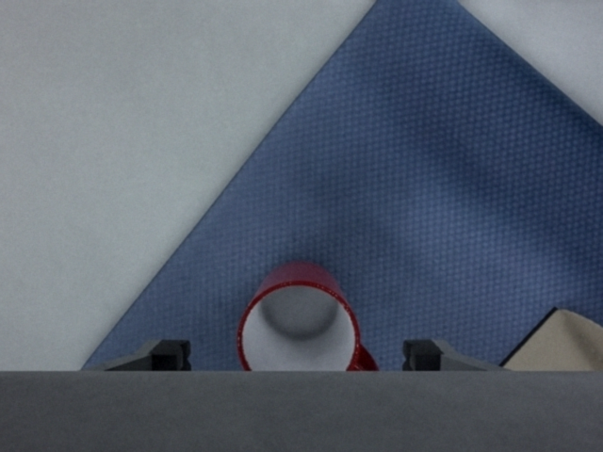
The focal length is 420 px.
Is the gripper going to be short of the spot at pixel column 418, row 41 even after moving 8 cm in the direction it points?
Yes
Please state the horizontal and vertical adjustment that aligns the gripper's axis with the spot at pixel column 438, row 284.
Move 10.9 cm to the right and 1.1 cm down.
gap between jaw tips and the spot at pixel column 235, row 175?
The spot at pixel column 235, row 175 is 19.7 cm away.
